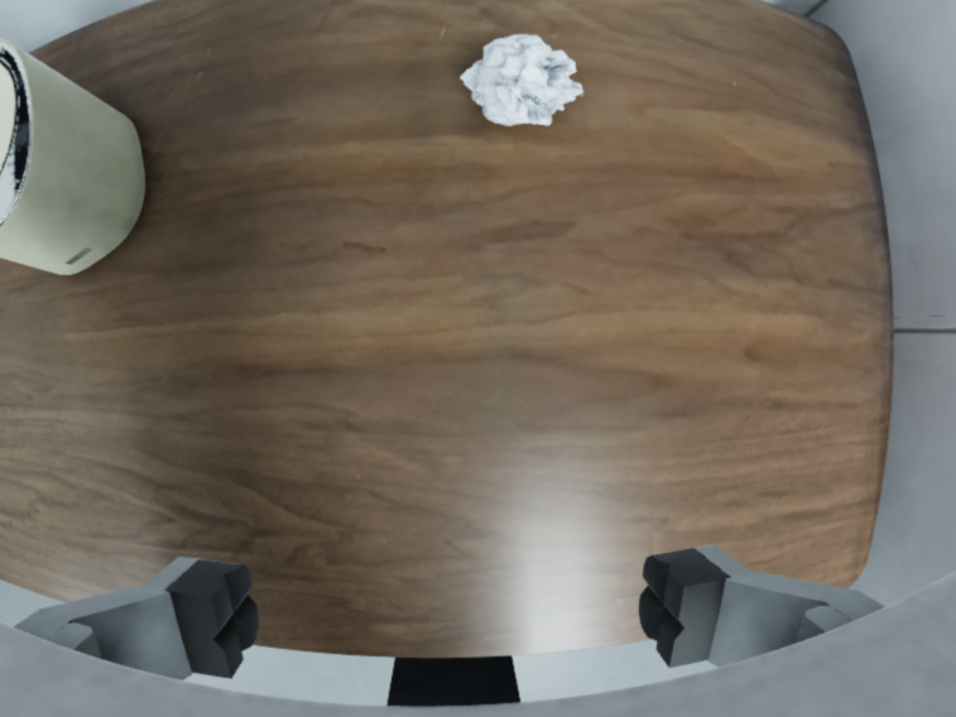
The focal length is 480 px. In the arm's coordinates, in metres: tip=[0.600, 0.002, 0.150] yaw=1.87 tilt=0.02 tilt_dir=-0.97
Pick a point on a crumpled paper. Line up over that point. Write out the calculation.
Crumpled paper: pixel (513, 63)
Spot straight below the gripper: (450, 413)
Offset right in the picture ≈ 0.041 m
Offset up in the picture ≈ 0.222 m
Picture right, in the arm's axes = (cos(yaw), sin(yaw)) = (cos(1.87), sin(1.87)) = (-0.295, 0.956)
Picture up, in the arm's axes = (-sin(yaw), cos(yaw)) = (-0.956, -0.295)
Move = offset right · picture right + offset up · picture up = 0.041 · (-0.295, 0.956) + 0.222 · (-0.956, -0.295) = (-0.224, -0.026) m
New position = tip + move = (0.600, 0.002) + (-0.224, -0.026) = (0.376, -0.024) m
Length of the move = √((-0.224)² + (-0.026)²) = 0.226 m
Lined up already (within 0.02 m)? 0.226 ≥ 0.02, so no
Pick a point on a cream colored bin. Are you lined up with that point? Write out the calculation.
Cream colored bin: pixel (39, 189)
Spot straight below the gripper: (450, 413)
Offset right in the picture ≈ -0.260 m
Offset up in the picture ≈ 0.155 m
Picture right, in the arm's axes = (cos(yaw), sin(yaw)) = (cos(1.87), sin(1.87)) = (-0.295, 0.956)
Picture up, in the arm's axes = (-sin(yaw), cos(yaw)) = (-0.956, -0.295)
Move = offset right · picture right + offset up · picture up = -0.260 · (-0.295, 0.956) + 0.155 · (-0.956, -0.295) = (-0.071, -0.294) m
New position = tip + move = (0.600, 0.002) + (-0.071, -0.294) = (0.529, -0.292) m
Length of the move = √((-0.071)² + (-0.294)²) = 0.302 m
Lined up (within 0.02 m)? 0.302 ≥ 0.02, so no
